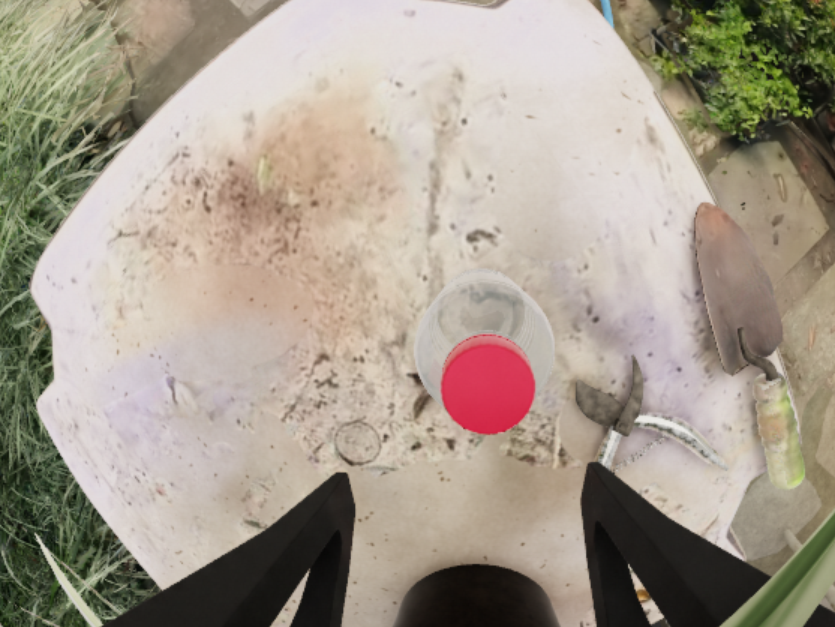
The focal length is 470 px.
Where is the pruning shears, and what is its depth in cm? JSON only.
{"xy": [589, 407], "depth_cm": 35.3}
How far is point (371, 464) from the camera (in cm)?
37.2
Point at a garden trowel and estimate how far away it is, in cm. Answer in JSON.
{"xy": [742, 332], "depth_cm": 33.4}
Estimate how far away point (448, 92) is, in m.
0.295
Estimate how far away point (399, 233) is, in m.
0.323
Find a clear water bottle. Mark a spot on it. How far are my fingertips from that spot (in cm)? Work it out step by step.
Where the fingertips would meet: pixel (466, 487), depth ≈ 11.5 cm
Clear water bottle: pixel (451, 323), depth ≈ 18.0 cm
Ahead = object depth − fingertip depth = 18.0 − 11.5 = 6.5 cm
Right of the fingertips ≈ -0.7 cm
Down from the fingertips ≈ -4.8 cm
Total distance = √(ahead² + right² + down²) = √(6.5² + (-0.7)² + (-4.8)²) = 8.1 cm
